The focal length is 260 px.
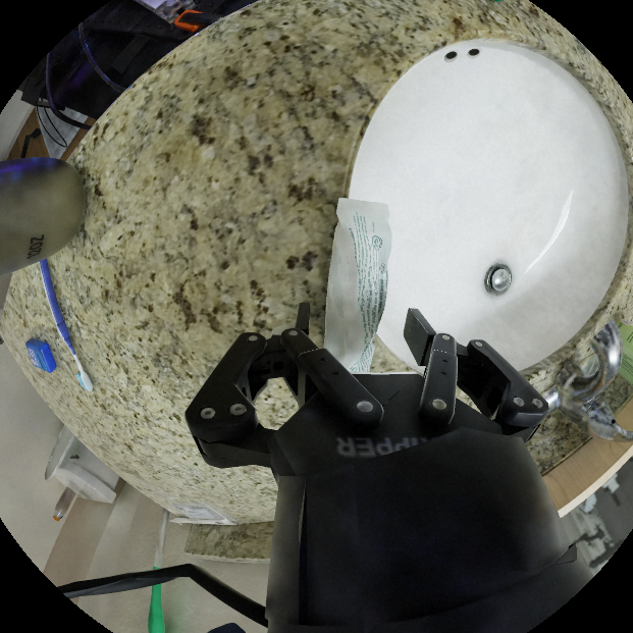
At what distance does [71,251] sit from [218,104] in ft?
0.602

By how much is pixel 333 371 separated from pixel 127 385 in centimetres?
25.4

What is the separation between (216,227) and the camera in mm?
161

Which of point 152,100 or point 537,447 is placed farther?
point 537,447

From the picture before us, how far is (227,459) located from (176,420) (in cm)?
21.2

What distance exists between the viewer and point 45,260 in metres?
0.157

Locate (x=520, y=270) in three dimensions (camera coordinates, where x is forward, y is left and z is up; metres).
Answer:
(0.323, -0.325, 0.073)

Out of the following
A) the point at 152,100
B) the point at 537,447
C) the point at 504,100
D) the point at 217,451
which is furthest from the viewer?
the point at 537,447

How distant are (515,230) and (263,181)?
14.35 inches

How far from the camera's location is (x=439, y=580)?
0.019 metres

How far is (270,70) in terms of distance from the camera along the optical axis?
0.114 metres

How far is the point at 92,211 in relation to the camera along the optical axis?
5.82 inches

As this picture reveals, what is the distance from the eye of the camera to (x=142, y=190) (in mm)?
146

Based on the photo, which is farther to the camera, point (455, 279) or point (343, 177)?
point (455, 279)

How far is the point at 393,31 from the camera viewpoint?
0.096 m

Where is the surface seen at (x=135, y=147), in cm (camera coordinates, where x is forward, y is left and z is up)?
(13.1, 13.4, 12.4)

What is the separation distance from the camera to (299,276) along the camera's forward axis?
176 millimetres
